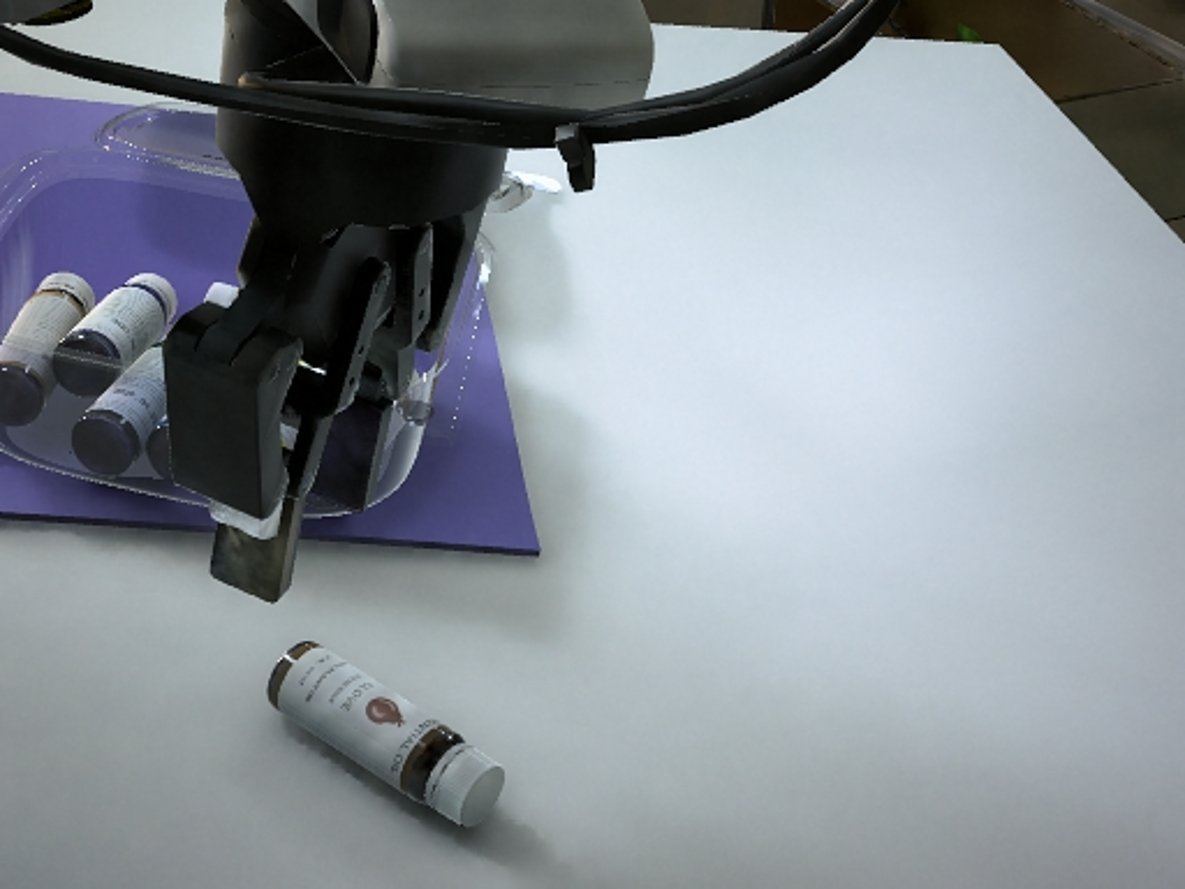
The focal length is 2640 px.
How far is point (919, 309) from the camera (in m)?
1.131
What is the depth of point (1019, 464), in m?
1.032
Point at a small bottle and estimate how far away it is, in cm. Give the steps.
Location: (320, 695)
Edge pixels: (339, 749), (381, 684)
Size in the image = sqrt((381 - 339)^2 + (749 - 684)^2) = 77 px
Real size: about 2.3 cm
Depth = focal length * real size / size in the image = 2640 * 2.3 / 77 = 78.9 cm
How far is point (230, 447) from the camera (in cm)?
65.2
